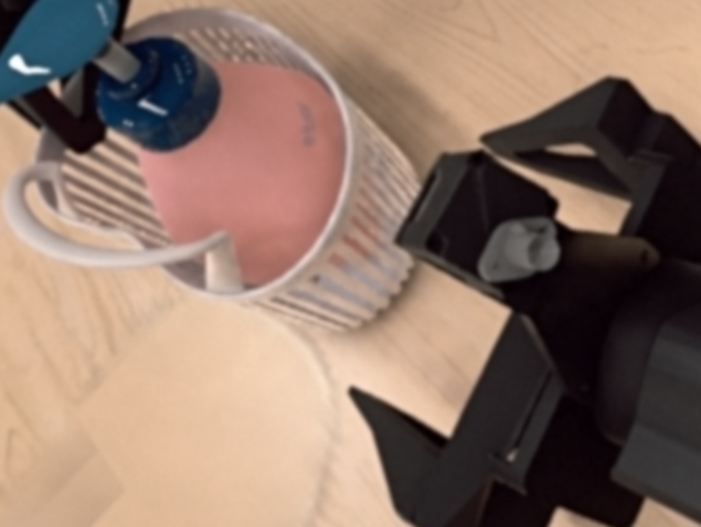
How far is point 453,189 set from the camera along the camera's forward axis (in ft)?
0.650

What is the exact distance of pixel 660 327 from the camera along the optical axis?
0.755ft

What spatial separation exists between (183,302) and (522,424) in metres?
0.239

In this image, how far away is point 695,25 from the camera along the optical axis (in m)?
0.386

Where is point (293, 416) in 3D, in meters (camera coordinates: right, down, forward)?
(-0.021, 0.063, 0.416)

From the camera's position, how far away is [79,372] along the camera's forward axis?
0.470 metres

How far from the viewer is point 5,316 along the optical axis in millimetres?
498

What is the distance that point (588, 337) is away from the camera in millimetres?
243

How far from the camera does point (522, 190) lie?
20.1 cm

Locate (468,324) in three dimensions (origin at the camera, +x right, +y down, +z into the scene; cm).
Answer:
(5.1, 2.5, 39.3)

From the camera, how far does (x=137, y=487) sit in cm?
43.8

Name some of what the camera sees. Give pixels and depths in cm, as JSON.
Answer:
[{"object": "white basket", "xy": [352, 284], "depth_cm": 36.4}]
